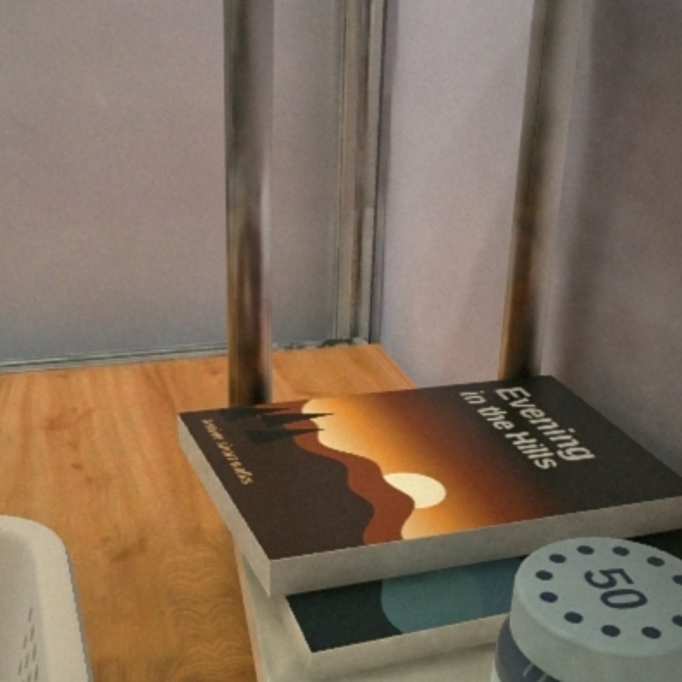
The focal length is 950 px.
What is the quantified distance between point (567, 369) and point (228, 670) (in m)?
0.26

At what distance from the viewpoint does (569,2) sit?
48.4 cm

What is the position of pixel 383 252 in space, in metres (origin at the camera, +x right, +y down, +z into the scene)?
(0.039, -0.082, 0.885)

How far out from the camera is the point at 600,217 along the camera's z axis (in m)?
0.52

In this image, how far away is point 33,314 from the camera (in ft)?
2.75

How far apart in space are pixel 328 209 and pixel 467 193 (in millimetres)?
215

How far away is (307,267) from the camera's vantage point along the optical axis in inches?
35.20

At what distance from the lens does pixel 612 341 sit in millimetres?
520

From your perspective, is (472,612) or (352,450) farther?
(352,450)

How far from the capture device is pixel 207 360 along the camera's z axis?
819 mm

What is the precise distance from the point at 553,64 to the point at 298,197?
40.2cm

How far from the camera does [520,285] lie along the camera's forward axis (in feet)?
1.76

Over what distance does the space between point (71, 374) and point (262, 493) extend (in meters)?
0.41

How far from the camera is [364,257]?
0.88 metres

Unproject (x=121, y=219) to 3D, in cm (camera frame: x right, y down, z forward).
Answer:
(-19.0, -10.5, 83.0)

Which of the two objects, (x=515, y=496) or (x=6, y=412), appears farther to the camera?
(x=6, y=412)

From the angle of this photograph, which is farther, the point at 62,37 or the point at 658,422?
the point at 62,37
